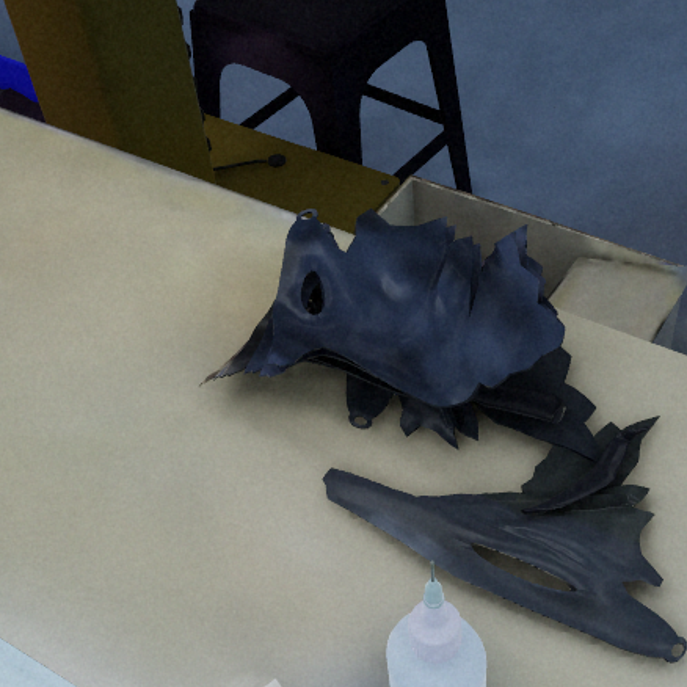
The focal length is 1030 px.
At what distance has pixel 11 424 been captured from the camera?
1.981 feet

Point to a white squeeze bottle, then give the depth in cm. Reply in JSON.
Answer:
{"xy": [432, 650], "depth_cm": 40.7}

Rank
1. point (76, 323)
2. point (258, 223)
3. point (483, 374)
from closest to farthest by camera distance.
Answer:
point (483, 374) → point (76, 323) → point (258, 223)

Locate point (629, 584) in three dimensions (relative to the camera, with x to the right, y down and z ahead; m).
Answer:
(0.139, 0.117, 0.497)

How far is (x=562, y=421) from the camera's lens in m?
0.560

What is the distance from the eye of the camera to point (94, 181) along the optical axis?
2.490 ft

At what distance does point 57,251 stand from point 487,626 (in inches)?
15.48

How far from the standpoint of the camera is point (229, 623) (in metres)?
0.503

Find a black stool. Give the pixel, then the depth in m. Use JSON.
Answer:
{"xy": [325, 27], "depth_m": 1.481}

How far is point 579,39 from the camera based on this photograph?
2.218m

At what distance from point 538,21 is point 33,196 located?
1.780 meters

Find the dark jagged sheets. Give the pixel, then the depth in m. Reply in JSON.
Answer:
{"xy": [425, 339], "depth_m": 0.546}

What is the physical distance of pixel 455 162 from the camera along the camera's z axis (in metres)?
1.796

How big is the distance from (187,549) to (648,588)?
232 millimetres

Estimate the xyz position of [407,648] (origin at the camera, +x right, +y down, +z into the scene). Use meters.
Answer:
(0.026, 0.125, 0.423)

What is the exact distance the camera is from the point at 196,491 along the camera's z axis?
55.9 cm

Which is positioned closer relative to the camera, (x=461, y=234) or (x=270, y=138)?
(x=461, y=234)

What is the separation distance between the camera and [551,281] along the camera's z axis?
141.6 centimetres

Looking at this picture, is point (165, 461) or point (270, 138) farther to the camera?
point (270, 138)

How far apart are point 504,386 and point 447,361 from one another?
0.180ft
